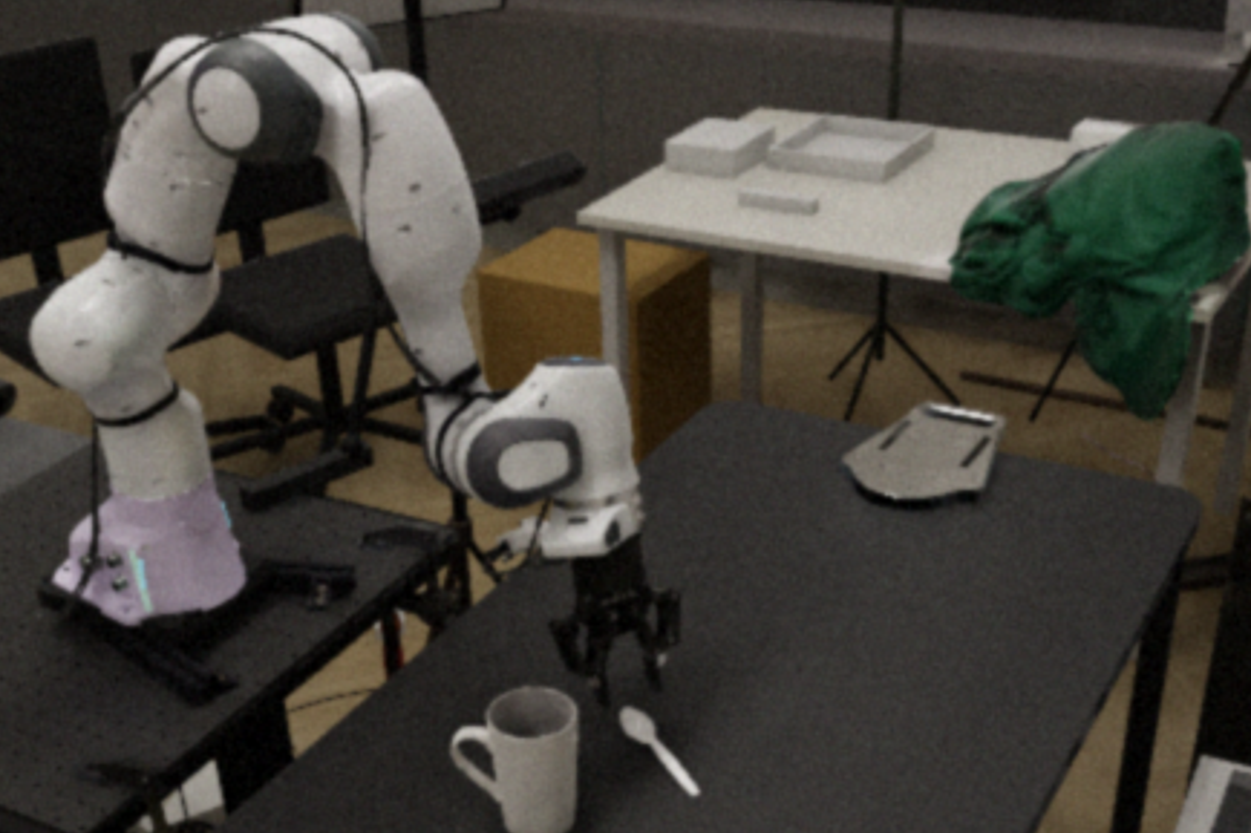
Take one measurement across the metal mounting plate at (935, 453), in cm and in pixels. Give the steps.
Physical span ≈ 18.8 cm
Edges: (848, 455), (993, 455)
Apparent span = 993 - 848 = 145 px
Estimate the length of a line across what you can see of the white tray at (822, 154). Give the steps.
Physical span ≈ 29.0 cm
Edges: (781, 141), (921, 156)
Apparent span = √((921 - 781)² + (156 - 141)²) = 141 px
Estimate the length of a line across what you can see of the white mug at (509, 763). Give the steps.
Physical span ≈ 11.8 cm
Edges: (458, 763), (576, 763)
Apparent span = 576 - 458 = 118 px
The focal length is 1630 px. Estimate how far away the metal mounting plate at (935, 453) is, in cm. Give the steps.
Depth = focal length · physical span / apparent span = 1630 · 18.8 / 145 = 211.3 cm
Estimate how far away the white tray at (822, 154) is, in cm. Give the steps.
Depth = focal length · physical span / apparent span = 1630 · 29.0 / 141 = 335.2 cm
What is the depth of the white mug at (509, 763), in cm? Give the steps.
Depth = focal length · physical span / apparent span = 1630 · 11.8 / 118 = 163.0 cm
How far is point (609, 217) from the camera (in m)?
3.167
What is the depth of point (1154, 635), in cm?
214.8
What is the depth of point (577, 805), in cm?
160.0
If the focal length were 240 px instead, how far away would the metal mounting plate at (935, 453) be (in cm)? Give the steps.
Depth = focal length · physical span / apparent span = 240 · 18.8 / 145 = 31.1 cm
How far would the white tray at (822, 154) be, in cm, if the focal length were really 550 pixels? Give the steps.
Depth = focal length · physical span / apparent span = 550 · 29.0 / 141 = 113.1 cm
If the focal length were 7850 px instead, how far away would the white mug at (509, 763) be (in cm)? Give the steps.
Depth = focal length · physical span / apparent span = 7850 · 11.8 / 118 = 785.0 cm
